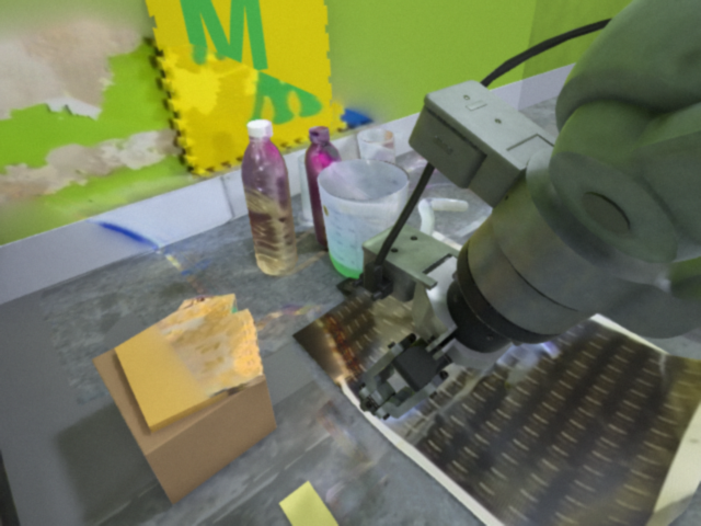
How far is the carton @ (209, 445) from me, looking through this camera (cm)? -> 38.6 cm
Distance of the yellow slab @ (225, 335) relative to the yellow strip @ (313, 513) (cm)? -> 17.9 cm
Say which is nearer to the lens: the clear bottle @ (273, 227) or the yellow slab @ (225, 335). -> the yellow slab
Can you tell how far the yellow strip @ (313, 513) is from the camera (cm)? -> 37.7 cm
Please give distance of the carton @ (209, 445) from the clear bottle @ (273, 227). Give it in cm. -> 29.6 cm
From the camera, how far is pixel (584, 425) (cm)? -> 43.5 cm
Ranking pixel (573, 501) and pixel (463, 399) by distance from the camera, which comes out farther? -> pixel (463, 399)
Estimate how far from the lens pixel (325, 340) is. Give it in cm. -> 54.0 cm
